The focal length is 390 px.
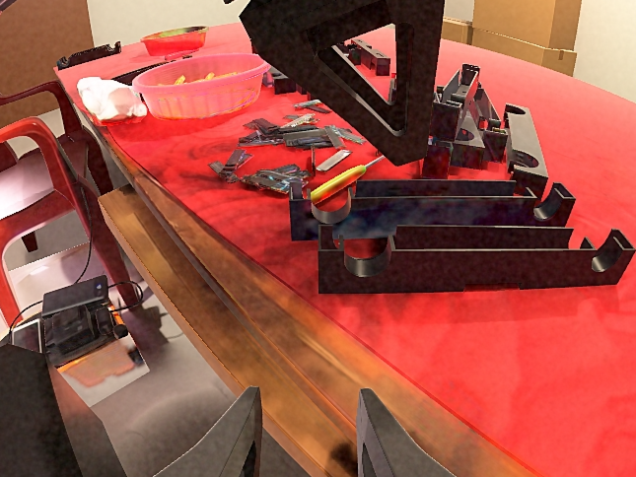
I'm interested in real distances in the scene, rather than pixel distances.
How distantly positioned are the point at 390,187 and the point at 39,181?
846mm

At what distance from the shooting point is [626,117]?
0.508 meters

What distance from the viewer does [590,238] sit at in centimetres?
23.6

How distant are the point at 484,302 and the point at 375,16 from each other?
150 millimetres

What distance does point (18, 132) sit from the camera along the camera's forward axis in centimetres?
51.7

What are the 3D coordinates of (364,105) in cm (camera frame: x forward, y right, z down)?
(14.2, 1.8, -5.1)

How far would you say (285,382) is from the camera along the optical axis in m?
0.176

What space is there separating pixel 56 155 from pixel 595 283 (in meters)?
0.779

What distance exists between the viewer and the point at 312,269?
0.705 ft

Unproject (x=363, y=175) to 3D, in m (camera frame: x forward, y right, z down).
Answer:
(0.299, 0.035, -0.049)

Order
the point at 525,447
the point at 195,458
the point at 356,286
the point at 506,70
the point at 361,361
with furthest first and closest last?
the point at 506,70, the point at 356,286, the point at 361,361, the point at 525,447, the point at 195,458

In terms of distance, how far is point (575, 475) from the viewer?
0.112m

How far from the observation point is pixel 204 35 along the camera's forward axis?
32.52 inches

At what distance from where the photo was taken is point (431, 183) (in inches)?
9.32

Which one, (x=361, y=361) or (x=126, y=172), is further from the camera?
(x=126, y=172)

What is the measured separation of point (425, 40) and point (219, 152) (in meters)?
0.256

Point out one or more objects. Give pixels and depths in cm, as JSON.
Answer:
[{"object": "red plastic chair", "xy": [55, 166], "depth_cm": 60.0}, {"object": "black plastic housing", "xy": [526, 263], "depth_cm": 18.6}, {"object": "pink basin", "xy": [182, 105], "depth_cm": 39.0}, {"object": "piled housing", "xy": [451, 121], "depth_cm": 27.8}, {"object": "dark grey strip", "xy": [259, 179], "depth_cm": 28.5}]

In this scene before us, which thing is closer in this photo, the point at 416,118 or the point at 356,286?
the point at 416,118
